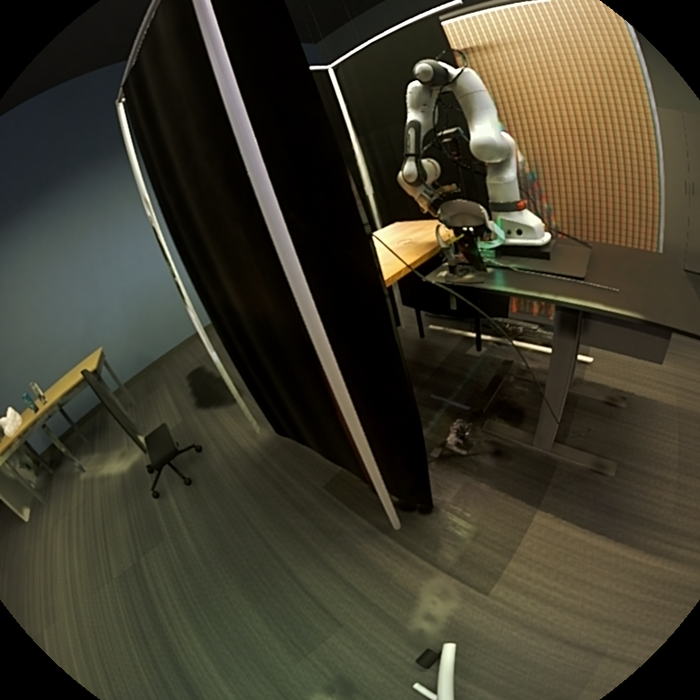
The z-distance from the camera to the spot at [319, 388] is 983 millimeters.
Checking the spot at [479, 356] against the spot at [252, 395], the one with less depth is the spot at [252, 395].
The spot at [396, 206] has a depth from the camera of 1775 millimeters.
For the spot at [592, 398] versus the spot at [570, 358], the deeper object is the spot at [592, 398].
